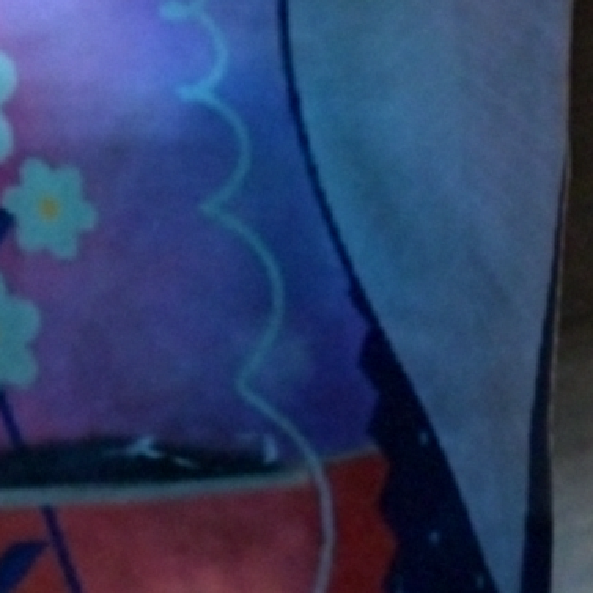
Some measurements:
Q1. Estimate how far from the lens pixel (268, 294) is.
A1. 7.3 cm

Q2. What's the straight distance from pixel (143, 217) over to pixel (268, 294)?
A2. 1.4 cm

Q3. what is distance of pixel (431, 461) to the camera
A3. 7.3 cm

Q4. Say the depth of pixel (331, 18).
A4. 7.3 cm

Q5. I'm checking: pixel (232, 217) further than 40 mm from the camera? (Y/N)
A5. Y

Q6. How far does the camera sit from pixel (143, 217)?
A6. 7.4 cm

